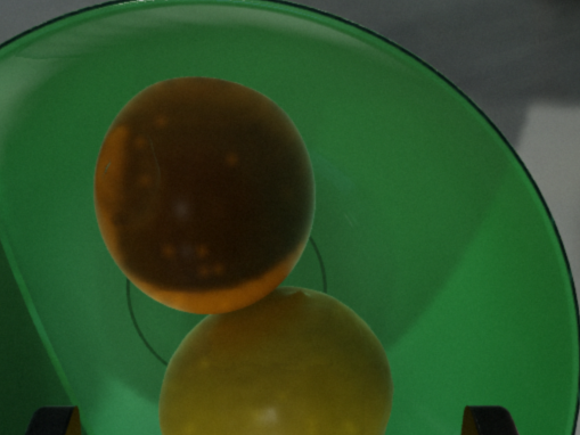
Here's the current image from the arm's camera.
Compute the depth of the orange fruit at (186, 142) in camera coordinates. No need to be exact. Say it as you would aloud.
nineteen centimetres
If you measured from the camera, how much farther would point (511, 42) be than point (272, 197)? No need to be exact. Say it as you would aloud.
five centimetres
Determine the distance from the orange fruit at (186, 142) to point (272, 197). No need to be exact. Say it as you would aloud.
two centimetres
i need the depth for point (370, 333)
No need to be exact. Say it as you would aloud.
twenty-two centimetres
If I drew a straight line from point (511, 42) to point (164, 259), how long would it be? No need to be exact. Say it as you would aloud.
twelve centimetres
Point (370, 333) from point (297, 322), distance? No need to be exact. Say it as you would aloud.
two centimetres
